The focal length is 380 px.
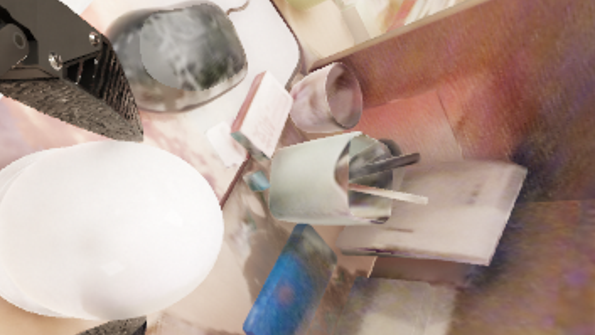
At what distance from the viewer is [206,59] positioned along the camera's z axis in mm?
272

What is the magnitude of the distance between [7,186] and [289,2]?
30.5 centimetres

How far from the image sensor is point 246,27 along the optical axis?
0.36 meters

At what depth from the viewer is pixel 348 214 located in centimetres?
29.1

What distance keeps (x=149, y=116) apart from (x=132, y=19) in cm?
6.2

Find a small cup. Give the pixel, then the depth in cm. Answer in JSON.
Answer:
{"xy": [317, 105], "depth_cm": 35.6}

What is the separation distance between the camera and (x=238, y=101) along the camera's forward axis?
0.34 metres

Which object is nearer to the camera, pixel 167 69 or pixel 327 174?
pixel 167 69

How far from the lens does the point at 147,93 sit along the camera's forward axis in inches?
9.95

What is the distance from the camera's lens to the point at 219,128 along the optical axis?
1.045 ft

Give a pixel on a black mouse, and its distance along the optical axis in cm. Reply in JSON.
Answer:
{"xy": [171, 76], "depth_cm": 25.7}

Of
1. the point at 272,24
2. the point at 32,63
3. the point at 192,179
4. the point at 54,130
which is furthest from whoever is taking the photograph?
the point at 272,24

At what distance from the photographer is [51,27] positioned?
0.388ft

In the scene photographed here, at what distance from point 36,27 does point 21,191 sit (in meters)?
0.08

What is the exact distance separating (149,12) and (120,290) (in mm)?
192

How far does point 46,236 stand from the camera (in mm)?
137

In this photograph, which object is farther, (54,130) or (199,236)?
(54,130)

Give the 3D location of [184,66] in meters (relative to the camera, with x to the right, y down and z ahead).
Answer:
(-0.075, -0.064, 0.261)

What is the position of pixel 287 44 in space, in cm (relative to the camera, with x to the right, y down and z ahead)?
(-1.0, -11.9, 39.7)
